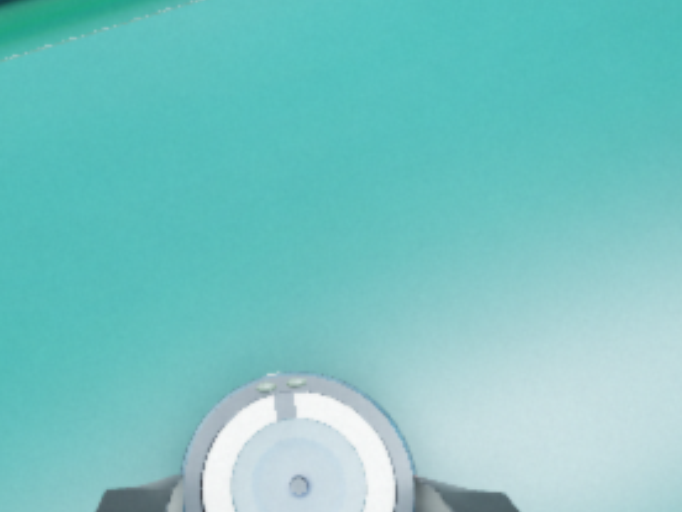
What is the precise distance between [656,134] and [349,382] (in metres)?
0.100

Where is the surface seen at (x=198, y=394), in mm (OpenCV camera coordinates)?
(-32, 31, 237)

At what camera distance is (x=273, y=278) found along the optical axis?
0.815 feet

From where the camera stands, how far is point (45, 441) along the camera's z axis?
9.09 inches

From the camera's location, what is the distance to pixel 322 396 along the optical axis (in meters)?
0.231

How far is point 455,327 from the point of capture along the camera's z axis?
0.248m

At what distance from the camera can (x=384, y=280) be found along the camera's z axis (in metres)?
0.250

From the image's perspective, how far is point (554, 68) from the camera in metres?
0.274

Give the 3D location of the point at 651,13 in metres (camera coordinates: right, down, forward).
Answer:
(0.080, -0.063, 0.282)

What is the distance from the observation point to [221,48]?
0.269 meters

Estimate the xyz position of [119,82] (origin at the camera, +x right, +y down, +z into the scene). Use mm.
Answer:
(-56, -44, 263)

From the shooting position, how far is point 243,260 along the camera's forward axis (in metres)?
0.249

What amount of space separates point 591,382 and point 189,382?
91 mm

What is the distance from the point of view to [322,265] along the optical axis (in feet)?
0.821
